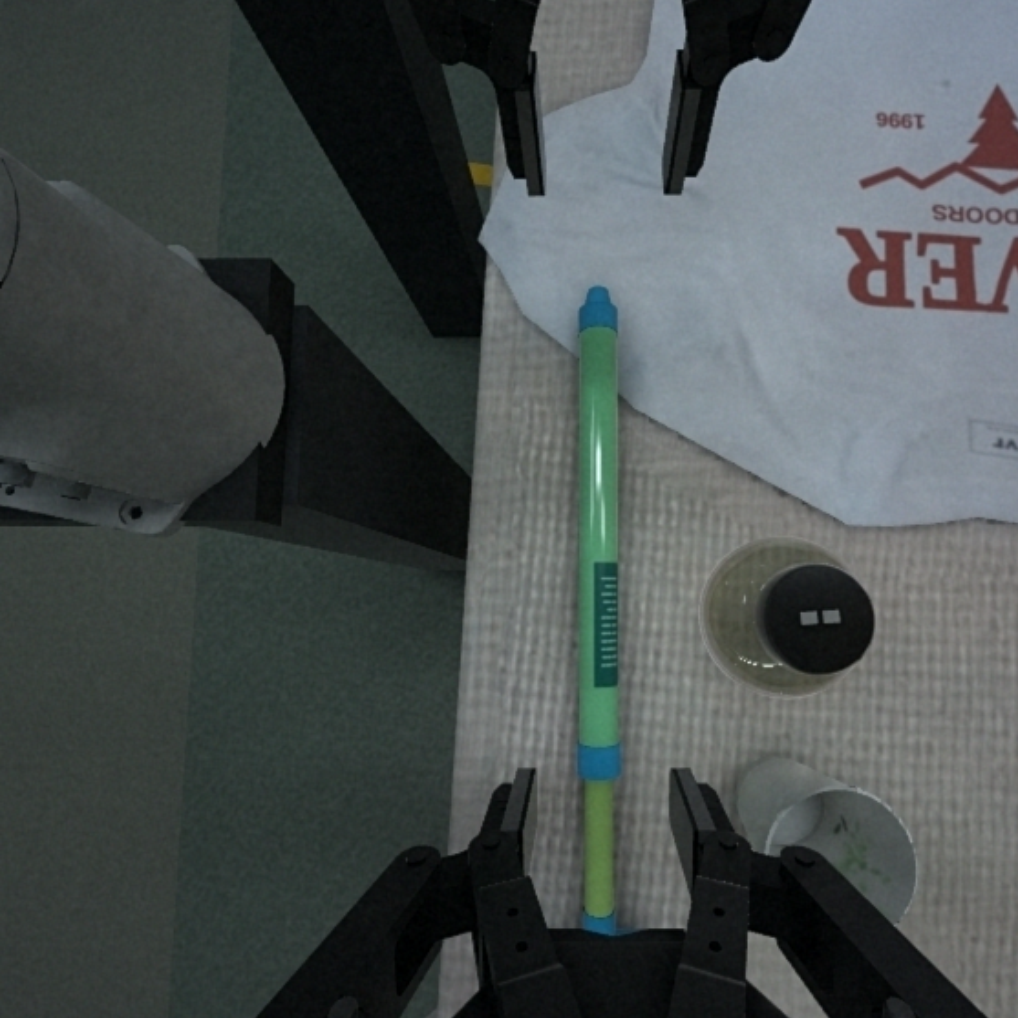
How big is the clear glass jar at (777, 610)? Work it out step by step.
Actual span ≈ 9.1 cm
Endpoints: (723, 557), (844, 677)
Span in pixels = √((844 − 723)² + (677 − 557)²) = 170 px
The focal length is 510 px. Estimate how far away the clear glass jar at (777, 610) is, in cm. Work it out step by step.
Depth = focal length × actual span ÷ span in pixels = 510 × 9.1 ÷ 170 = 27.3 cm
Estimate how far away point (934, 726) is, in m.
0.325
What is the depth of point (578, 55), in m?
0.371
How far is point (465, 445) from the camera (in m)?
1.083
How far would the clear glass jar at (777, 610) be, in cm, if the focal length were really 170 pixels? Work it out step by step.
Depth = focal length × actual span ÷ span in pixels = 170 × 9.1 ÷ 170 = 9.1 cm
